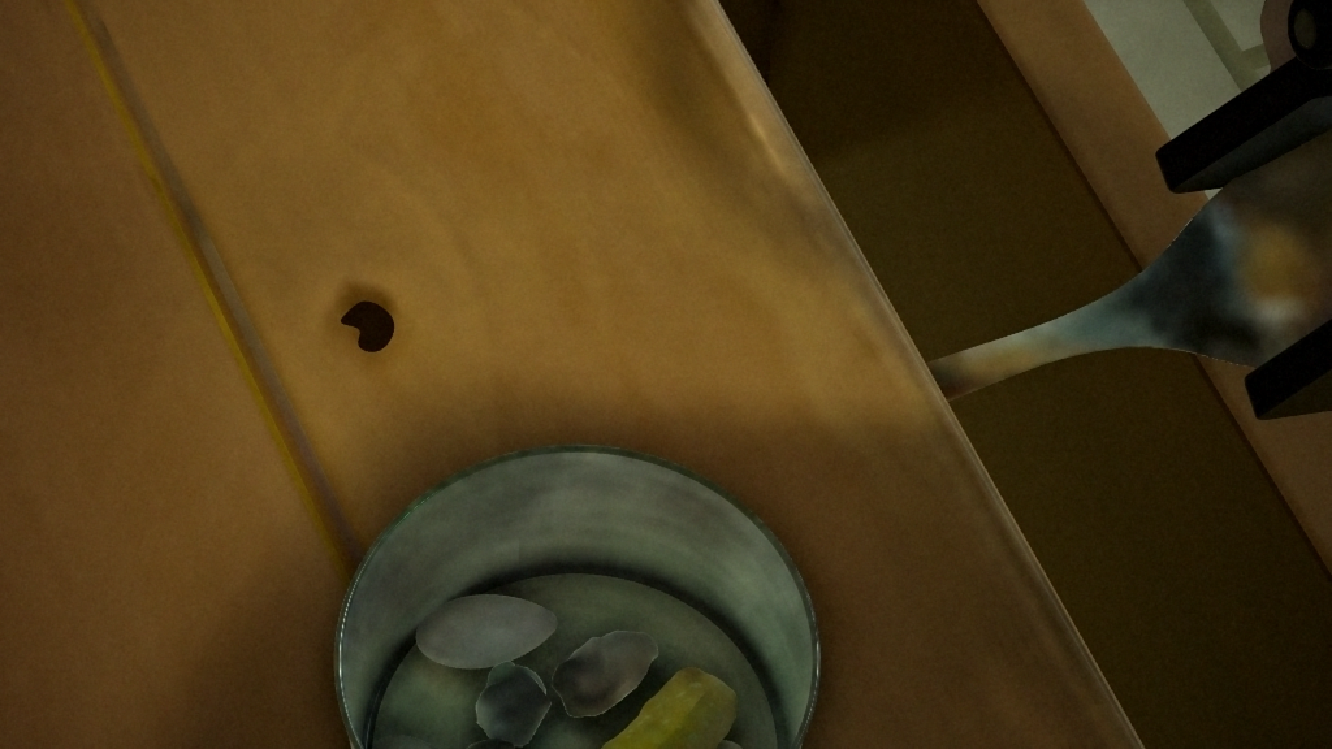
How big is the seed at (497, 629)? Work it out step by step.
Real size ≈ 1.9 cm
Endpoints: (416, 636), (556, 625)
Size in pixels = √((556 − 416)² + (636 − 625)²) = 140 px
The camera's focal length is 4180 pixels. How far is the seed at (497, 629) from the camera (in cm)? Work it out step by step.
Depth = focal length × real size / size in pixels = 4180 × 1.9 / 140 = 56.7 cm
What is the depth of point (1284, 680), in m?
0.715
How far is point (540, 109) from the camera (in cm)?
60.8
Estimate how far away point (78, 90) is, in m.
0.608
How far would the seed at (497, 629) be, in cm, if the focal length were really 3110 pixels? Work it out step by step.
Depth = focal length × real size / size in pixels = 3110 × 1.9 / 140 = 42.2 cm
